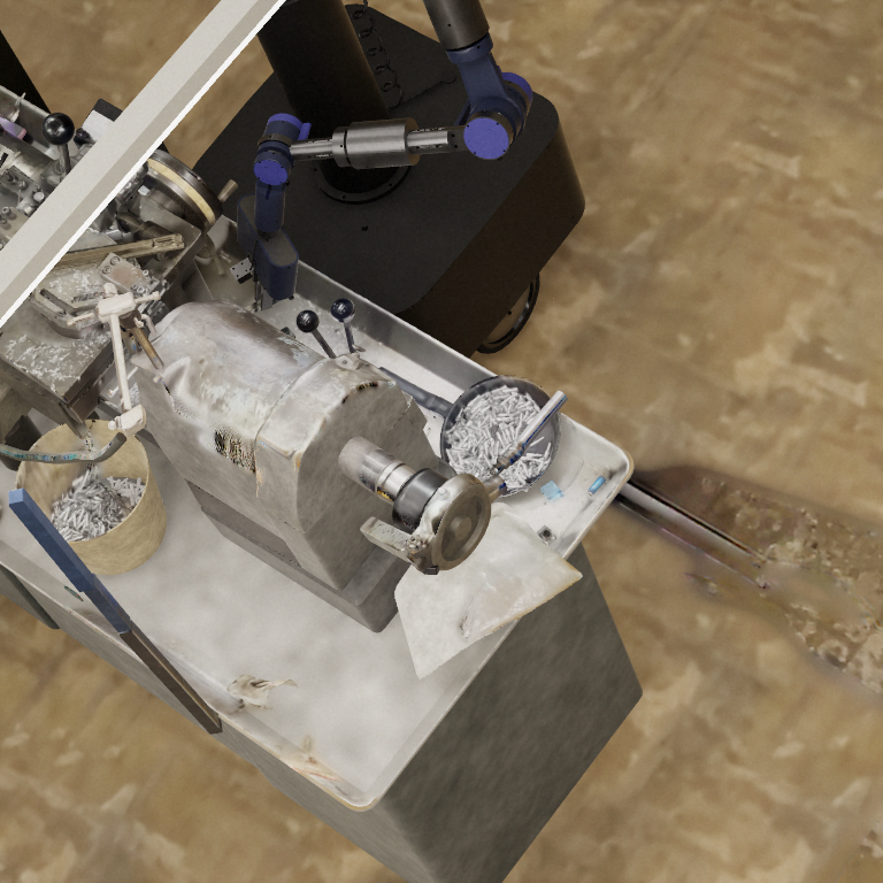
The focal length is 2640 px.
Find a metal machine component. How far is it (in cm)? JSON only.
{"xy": [463, 512], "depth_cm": 364.2}
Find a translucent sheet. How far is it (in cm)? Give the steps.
Pixel: (538, 575)
Endpoints: (403, 629), (541, 538)
Size in the image = sqrt((541 - 403)^2 + (629 - 538)^2) = 165 px
Real size ≈ 26.0 cm
Depth = focal length * real size / size in the image = 2640 * 26.0 / 165 = 416.0 cm
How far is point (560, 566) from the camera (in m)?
3.947
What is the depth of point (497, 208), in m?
4.822
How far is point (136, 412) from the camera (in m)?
3.521
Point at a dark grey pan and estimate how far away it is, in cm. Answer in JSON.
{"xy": [432, 404], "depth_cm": 413.4}
